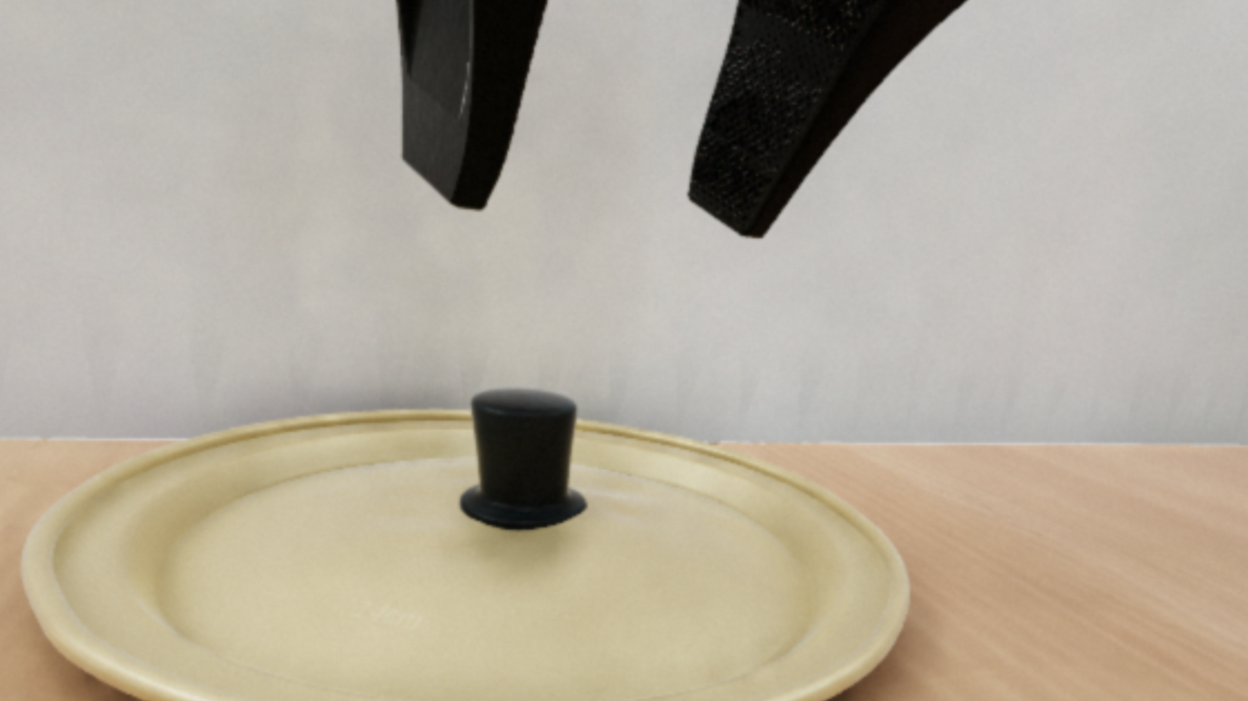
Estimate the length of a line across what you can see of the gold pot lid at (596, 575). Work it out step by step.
True span ≈ 15.6 cm
Opposite edges: (22, 575), (907, 575)
Span in the image = 907 - 22 = 885 px
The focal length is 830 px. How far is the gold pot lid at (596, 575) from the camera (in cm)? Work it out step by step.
Depth = focal length · true span / span in the image = 830 · 15.6 / 885 = 14.6 cm
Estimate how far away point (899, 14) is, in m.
0.147
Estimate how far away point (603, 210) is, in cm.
26.7
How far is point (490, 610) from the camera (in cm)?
13.9
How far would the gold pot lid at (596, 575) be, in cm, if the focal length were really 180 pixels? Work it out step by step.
Depth = focal length · true span / span in the image = 180 · 15.6 / 885 = 3.2 cm
